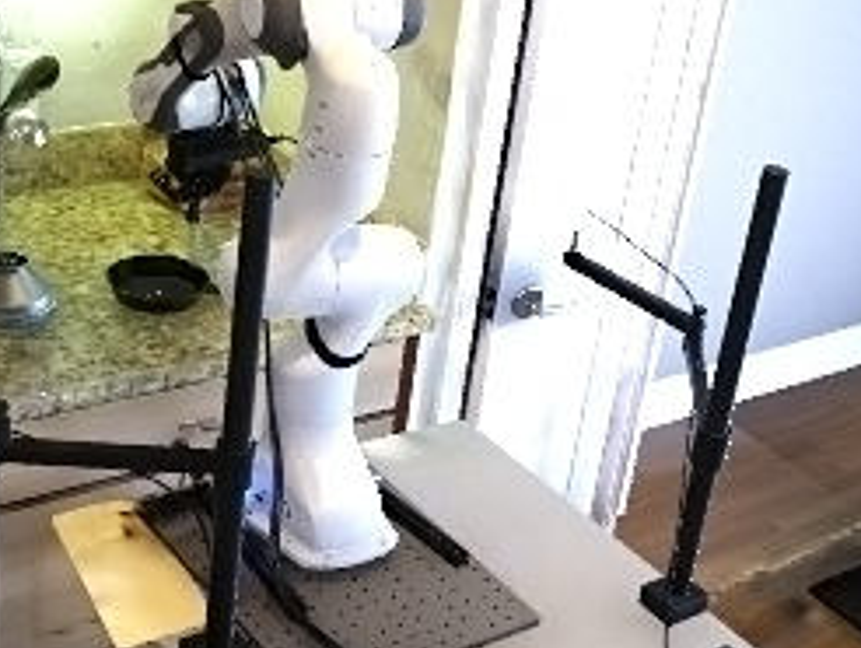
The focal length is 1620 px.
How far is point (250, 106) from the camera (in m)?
2.165
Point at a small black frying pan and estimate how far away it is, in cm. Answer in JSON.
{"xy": [162, 281], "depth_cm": 255.4}
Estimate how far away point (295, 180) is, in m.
1.886
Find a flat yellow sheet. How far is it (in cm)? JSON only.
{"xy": [155, 583], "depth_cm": 198.1}
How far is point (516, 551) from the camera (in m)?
2.163
